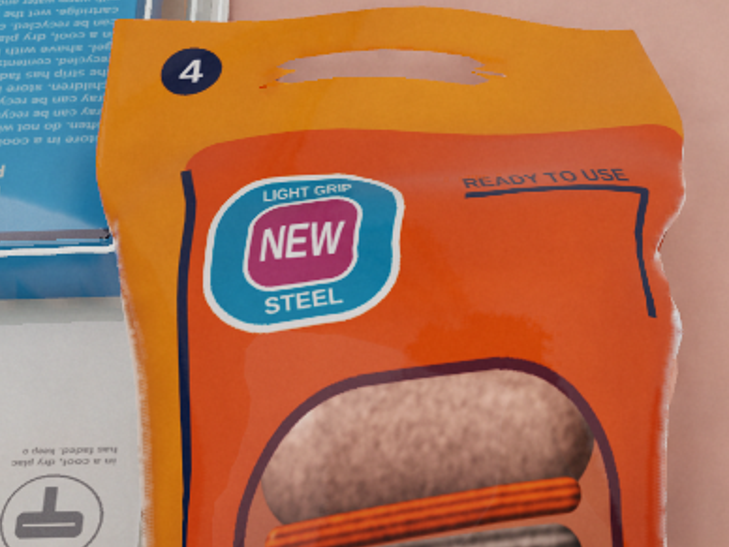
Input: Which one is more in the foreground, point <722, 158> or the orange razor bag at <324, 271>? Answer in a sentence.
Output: Of point <722, 158> and the orange razor bag at <324, 271>, nearest the camera position is the orange razor bag at <324, 271>.
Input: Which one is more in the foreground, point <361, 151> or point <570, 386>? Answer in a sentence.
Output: Of point <361, 151> and point <570, 386>, nearest the camera position is point <570, 386>.
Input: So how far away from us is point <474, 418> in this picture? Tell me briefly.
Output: In camera coordinates, point <474, 418> has a depth of 5.4 in.
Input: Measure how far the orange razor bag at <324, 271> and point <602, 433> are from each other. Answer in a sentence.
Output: The actual distance between the orange razor bag at <324, 271> and point <602, 433> is close to 1.4 in.
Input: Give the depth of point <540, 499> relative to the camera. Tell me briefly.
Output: Point <540, 499> sits 5.3 in from the camera.
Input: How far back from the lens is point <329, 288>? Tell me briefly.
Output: The camera is separated from point <329, 288> by 5.9 in.
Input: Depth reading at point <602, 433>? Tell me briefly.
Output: Looking through the camera, point <602, 433> is about 5.4 in away.
